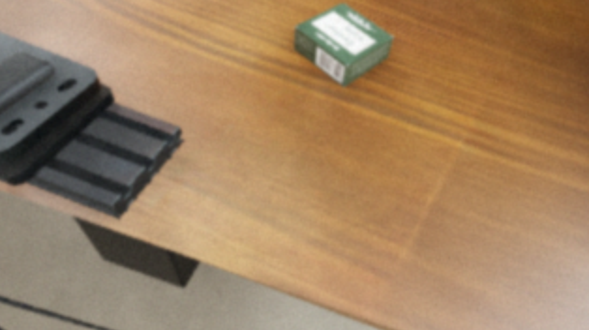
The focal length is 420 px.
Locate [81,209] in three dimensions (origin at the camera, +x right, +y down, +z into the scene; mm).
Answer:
(-117, 21, 283)

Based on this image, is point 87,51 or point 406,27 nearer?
point 87,51

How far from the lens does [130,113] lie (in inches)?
11.85

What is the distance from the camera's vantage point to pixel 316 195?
289mm

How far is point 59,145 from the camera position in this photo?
280 mm

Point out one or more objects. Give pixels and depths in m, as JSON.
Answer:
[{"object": "small dark green box", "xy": [331, 34], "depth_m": 0.342}]

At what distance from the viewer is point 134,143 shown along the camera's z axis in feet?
0.945

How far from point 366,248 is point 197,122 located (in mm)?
149

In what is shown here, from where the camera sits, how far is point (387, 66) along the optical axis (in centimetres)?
36.1

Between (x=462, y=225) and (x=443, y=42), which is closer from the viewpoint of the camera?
(x=462, y=225)

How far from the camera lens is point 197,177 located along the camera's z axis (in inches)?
11.64

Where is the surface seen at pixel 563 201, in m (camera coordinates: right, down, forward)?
(0.203, 0.029, 0.288)

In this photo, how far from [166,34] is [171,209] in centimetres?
16.5

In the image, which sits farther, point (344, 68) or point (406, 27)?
point (406, 27)

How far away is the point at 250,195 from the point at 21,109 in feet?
0.436

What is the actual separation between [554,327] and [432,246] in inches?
3.32

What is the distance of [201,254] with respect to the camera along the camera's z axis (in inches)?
10.56

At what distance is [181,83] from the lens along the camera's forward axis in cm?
34.0
